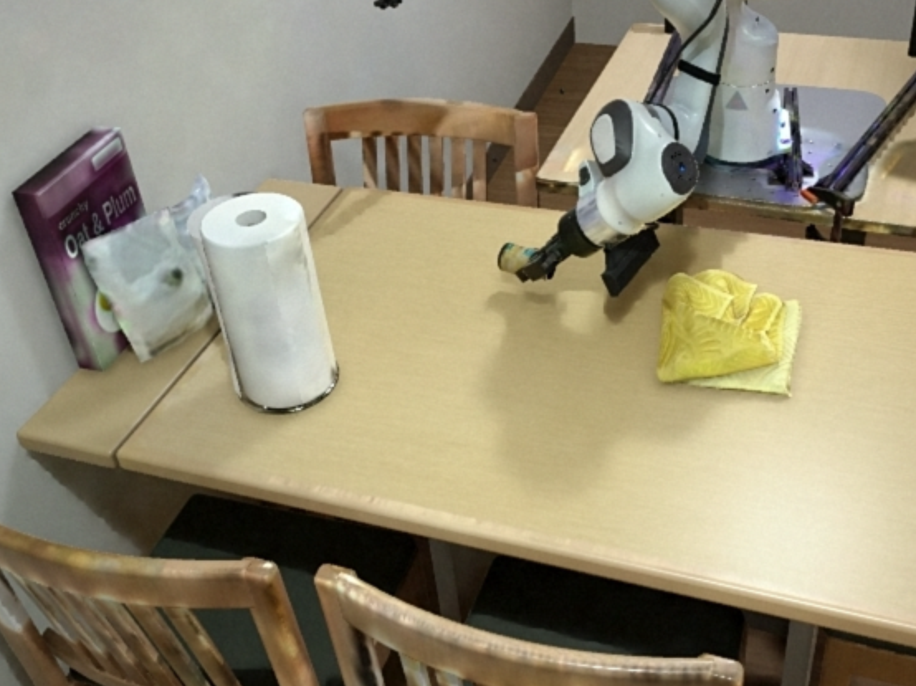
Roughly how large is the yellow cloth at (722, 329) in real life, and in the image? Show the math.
True span ≈ 19.6 cm
Edge pixels: (661, 323), (798, 338)
Span in pixels = √((798 - 661)² + (338 - 323)²) = 138 px
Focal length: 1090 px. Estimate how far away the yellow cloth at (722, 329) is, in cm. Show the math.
Distance from the camera = focal length · true span / span in pixels = 1090 · 19.6 / 138 = 154.8 cm
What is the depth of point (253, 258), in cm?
141.3
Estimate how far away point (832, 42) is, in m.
2.435
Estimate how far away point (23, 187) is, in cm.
152.1
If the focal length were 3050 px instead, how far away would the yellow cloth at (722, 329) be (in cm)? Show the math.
Distance from the camera = focal length · true span / span in pixels = 3050 · 19.6 / 138 = 433.2 cm
